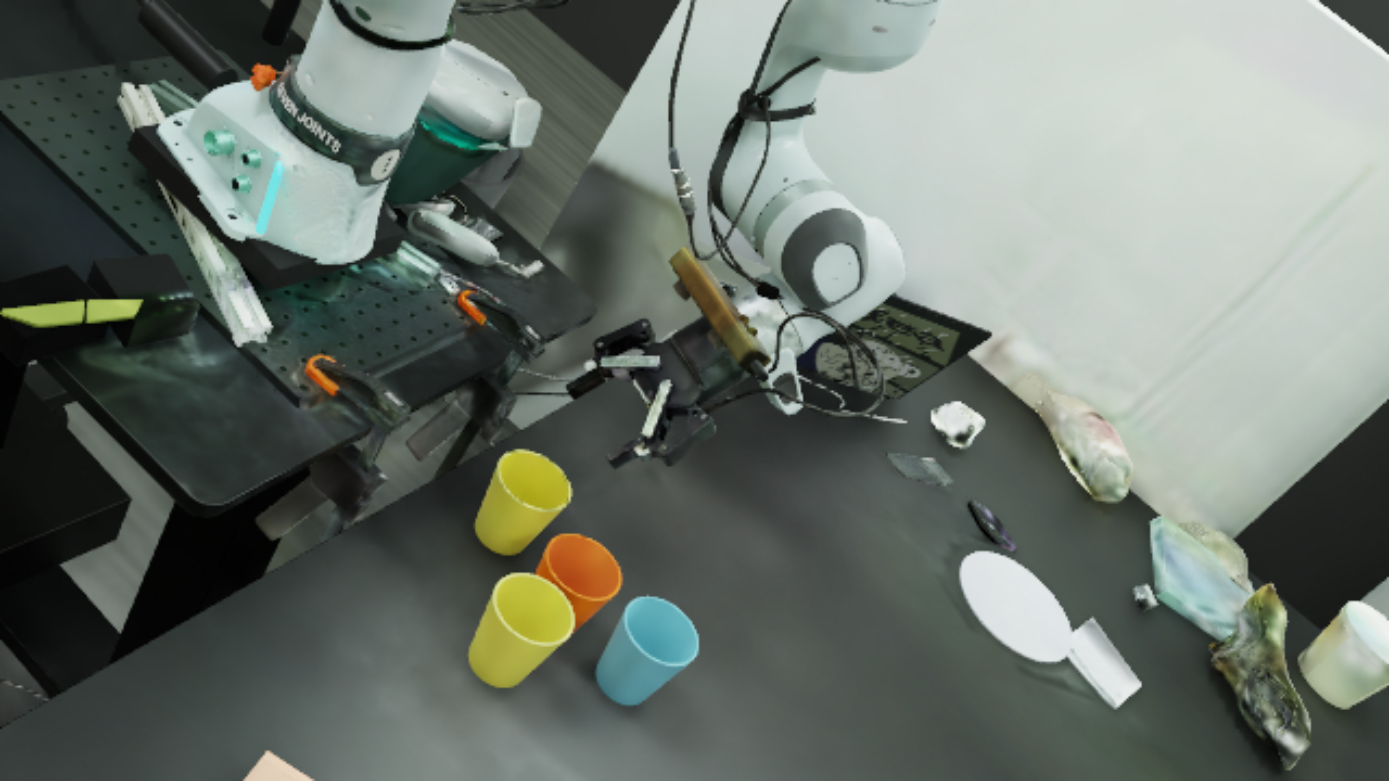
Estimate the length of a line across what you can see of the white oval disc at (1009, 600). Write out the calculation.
Physical size ≈ 17.1 cm
Endpoints: (966, 557), (1065, 657)
Size in pixels = √((1065 − 966)² + (657 − 557)²) = 141 px
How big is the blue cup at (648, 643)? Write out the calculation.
Physical size ≈ 10.2 cm
Endpoints: (603, 689), (681, 611)
Size in pixels = √((681 − 603)² + (689 − 611)²) = 110 px
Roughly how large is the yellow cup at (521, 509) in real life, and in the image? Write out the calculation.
Physical size ≈ 10.4 cm
Endpoints: (504, 554), (544, 455)
Size in pixels = √((544 − 504)² + (554 − 455)²) = 107 px
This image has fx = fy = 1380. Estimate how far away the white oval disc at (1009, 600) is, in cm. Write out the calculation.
Distance = focal length × physical size ÷ size in pixels = 1380 × 17.1 ÷ 141 = 167.4 cm
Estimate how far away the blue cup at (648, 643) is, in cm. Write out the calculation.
Distance = focal length × physical size ÷ size in pixels = 1380 × 10.2 ÷ 110 = 128.0 cm
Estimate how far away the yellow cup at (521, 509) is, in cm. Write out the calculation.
Distance = focal length × physical size ÷ size in pixels = 1380 × 10.4 ÷ 107 = 134.1 cm
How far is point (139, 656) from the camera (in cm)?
107.5
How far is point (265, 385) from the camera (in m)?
1.214
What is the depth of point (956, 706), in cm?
154.2
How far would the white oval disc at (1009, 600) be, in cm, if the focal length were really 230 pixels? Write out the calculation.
Distance = focal length × physical size ÷ size in pixels = 230 × 17.1 ÷ 141 = 27.9 cm
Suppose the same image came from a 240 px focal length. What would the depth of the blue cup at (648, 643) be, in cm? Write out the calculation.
Distance = focal length × physical size ÷ size in pixels = 240 × 10.2 ÷ 110 = 22.3 cm
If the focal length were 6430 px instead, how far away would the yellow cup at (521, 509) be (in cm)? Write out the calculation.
Distance = focal length × physical size ÷ size in pixels = 6430 × 10.4 ÷ 107 = 625.0 cm
